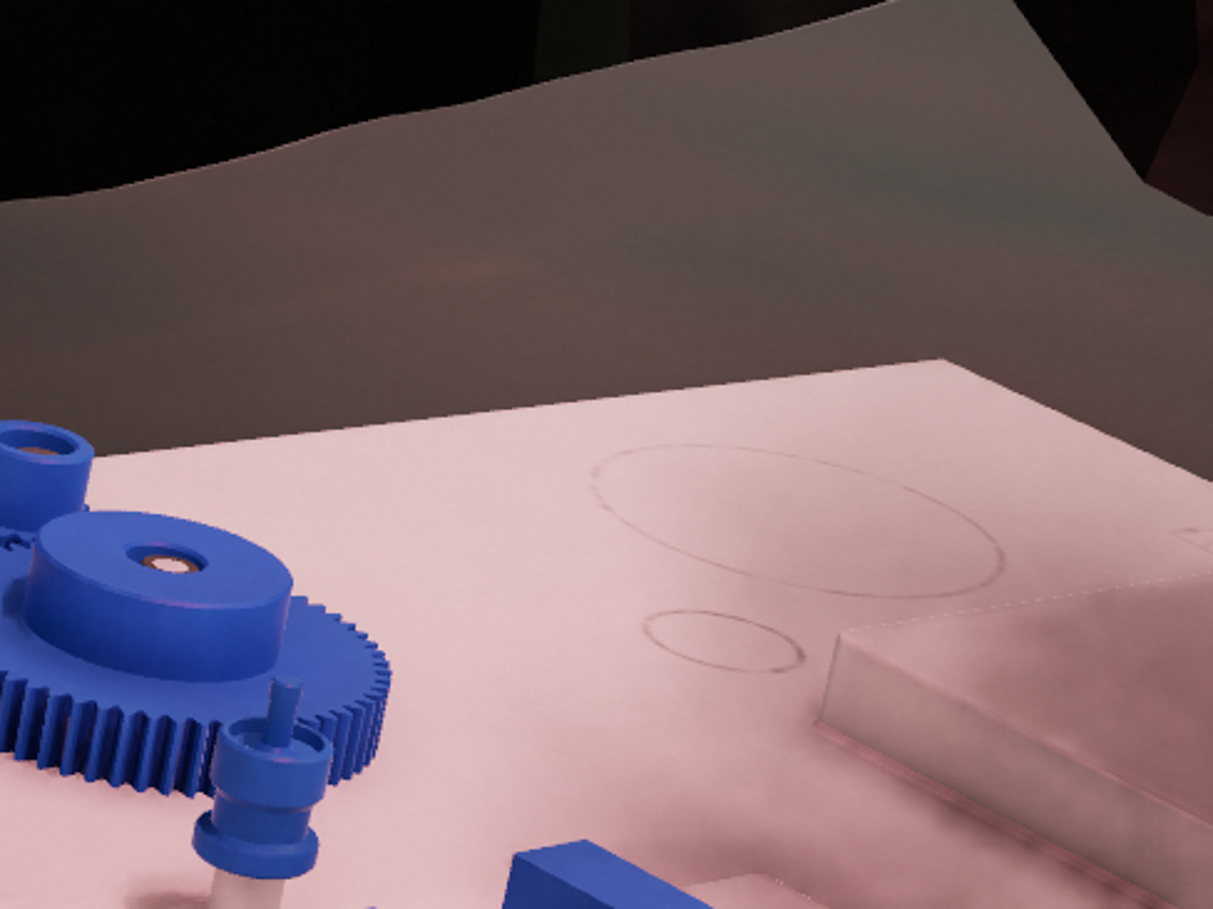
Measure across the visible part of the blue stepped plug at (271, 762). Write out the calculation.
Actual span ≈ 2.4 cm
Endpoints: (248, 876), (289, 675)
Apparent span = √((289 - 248)² + (876 - 675)²) = 205 px
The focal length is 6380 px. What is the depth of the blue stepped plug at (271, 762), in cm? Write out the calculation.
Distance = focal length · actual span / apparent span = 6380 · 2.4 / 205 = 74.7 cm
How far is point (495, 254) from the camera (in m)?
1.067
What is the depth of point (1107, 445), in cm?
100.6
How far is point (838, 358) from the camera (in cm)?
104.9
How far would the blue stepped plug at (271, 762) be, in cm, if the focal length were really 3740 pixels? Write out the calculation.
Distance = focal length · actual span / apparent span = 3740 · 2.4 / 205 = 43.8 cm
